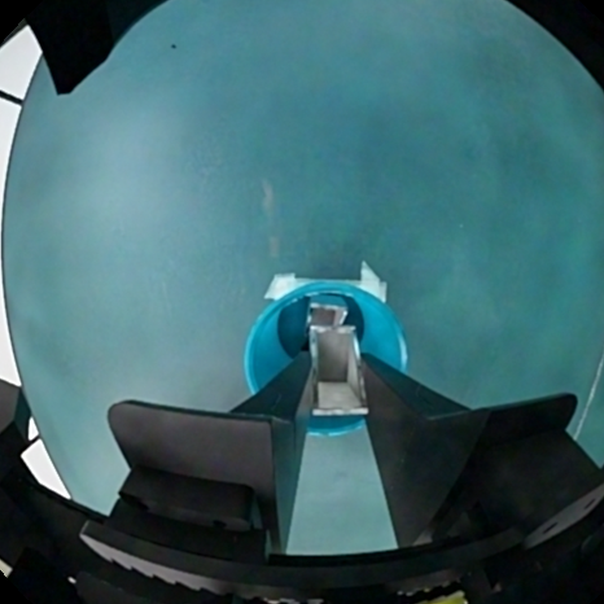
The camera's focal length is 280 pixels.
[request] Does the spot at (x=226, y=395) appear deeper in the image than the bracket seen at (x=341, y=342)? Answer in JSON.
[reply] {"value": true}
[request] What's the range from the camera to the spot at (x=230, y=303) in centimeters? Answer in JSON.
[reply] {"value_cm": 17.7}
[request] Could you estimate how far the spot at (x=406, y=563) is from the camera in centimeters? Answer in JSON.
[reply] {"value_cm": 2.3}
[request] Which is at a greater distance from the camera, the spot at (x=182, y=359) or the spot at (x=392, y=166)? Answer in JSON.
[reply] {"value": "spot at (x=182, y=359)"}
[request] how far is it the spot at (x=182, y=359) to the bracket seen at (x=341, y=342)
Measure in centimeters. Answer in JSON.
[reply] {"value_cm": 12.6}
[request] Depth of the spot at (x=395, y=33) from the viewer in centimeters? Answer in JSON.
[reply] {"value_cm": 13.8}
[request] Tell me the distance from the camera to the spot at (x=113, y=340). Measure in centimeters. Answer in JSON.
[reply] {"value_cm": 18.4}
